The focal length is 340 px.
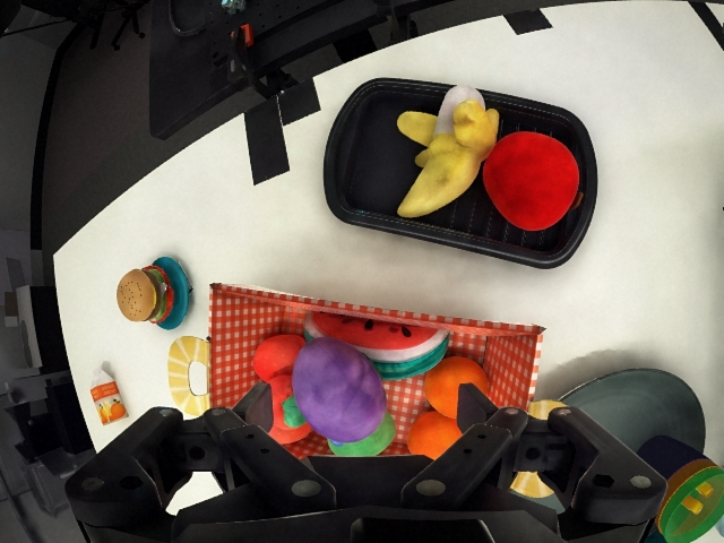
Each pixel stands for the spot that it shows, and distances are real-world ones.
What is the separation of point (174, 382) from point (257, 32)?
414mm

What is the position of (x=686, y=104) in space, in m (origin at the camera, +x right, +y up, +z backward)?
(0.372, 0.192, -0.223)

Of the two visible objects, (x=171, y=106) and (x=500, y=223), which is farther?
(x=171, y=106)

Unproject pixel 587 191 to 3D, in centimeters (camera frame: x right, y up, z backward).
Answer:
(19.8, 7.0, -24.4)

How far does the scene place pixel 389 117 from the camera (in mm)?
323

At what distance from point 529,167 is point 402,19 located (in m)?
0.297

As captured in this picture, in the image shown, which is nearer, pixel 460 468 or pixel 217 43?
pixel 460 468

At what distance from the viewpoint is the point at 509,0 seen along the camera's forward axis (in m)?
0.972

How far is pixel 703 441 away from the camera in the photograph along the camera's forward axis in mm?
188

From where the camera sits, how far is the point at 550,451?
0.090 m

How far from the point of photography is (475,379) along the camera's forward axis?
0.856 ft

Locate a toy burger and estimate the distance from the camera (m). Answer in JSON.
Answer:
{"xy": [146, 290], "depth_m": 0.353}

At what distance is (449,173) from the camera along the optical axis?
0.856ft

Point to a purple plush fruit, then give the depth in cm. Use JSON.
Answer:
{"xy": [336, 403], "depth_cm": 21.7}

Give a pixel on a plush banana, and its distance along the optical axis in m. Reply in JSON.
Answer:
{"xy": [458, 114], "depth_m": 0.219}

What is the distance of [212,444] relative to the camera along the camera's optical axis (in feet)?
0.310

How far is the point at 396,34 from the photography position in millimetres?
335

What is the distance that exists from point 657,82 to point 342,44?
0.561 meters

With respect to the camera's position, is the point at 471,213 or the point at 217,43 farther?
the point at 217,43

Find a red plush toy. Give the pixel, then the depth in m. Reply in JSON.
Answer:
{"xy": [529, 188], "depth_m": 0.212}

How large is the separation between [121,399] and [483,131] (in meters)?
0.653

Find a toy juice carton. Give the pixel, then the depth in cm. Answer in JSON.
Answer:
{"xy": [111, 399], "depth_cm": 43.7}
